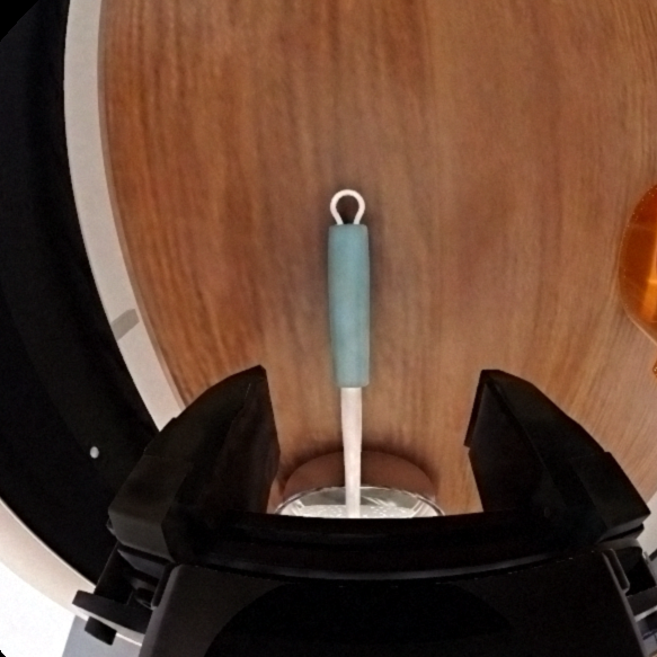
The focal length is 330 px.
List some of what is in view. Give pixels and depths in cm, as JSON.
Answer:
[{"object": "white skimmer", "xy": [346, 266], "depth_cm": 10.5}]

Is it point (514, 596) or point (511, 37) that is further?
point (511, 37)

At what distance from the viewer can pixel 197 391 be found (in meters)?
0.152

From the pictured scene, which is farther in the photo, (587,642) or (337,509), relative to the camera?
(337,509)

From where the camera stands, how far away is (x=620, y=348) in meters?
0.119

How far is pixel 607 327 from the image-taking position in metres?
0.116

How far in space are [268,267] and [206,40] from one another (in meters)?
0.094

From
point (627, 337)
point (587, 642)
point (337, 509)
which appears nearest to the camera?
point (587, 642)

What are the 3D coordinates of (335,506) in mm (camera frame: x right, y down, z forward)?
(2, 104, 174)

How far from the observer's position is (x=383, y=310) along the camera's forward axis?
0.125 metres

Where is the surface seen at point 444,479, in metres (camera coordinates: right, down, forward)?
(0.066, 0.087, 0.168)

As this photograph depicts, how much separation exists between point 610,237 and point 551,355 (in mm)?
61

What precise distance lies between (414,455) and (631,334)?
134 mm

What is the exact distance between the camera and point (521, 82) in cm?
7.9

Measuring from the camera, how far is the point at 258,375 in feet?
0.255

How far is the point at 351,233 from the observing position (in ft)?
0.334

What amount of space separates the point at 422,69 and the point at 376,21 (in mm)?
24

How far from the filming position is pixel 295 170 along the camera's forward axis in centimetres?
10.4
